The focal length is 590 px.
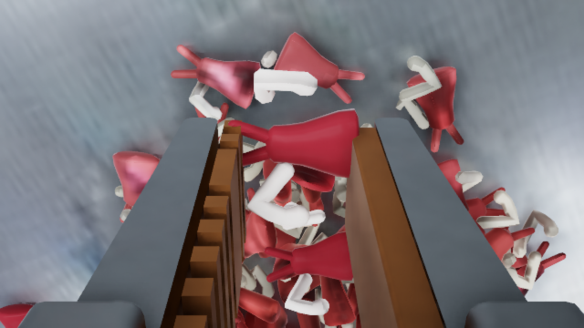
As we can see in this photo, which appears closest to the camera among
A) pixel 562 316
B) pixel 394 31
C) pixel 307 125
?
pixel 562 316

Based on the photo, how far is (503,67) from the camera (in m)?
0.105

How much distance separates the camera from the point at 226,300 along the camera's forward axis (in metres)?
0.052

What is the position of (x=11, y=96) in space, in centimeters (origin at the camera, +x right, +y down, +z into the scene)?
(-5.2, -1.3, 10.9)

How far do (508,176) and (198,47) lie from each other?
0.206ft

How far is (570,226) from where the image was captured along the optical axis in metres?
0.116

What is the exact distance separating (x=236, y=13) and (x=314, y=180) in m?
0.032

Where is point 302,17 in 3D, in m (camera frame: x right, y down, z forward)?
(0.002, -0.025, 0.102)

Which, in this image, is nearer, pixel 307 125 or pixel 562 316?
pixel 562 316

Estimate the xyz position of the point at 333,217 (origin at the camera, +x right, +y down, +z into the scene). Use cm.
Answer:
(0.8, 1.1, 11.6)

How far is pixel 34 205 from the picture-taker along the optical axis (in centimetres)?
11.7

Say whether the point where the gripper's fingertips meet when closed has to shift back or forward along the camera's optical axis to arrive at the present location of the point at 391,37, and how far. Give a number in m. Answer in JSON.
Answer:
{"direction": "forward", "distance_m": 0.030}

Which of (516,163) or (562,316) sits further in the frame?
(516,163)

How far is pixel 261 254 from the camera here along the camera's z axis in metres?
0.116

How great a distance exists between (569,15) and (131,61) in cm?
7.7

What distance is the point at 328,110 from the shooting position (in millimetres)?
108

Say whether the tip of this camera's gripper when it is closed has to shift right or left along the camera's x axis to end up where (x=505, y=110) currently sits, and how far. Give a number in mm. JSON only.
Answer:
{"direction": "right", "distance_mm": 38}

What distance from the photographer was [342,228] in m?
0.113

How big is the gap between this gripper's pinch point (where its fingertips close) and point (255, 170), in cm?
3.5

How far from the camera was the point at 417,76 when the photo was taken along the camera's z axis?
10.3 cm

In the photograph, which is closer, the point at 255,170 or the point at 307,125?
the point at 307,125

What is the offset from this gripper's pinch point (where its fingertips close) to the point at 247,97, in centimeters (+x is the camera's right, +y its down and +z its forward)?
(-0.8, -1.3, 3.0)

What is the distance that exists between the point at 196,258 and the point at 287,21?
0.067 metres

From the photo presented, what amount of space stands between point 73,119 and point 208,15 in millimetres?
33

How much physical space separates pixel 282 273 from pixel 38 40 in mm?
60

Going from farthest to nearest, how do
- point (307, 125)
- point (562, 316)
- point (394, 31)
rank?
point (394, 31)
point (307, 125)
point (562, 316)

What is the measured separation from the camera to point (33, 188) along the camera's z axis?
4.55 inches
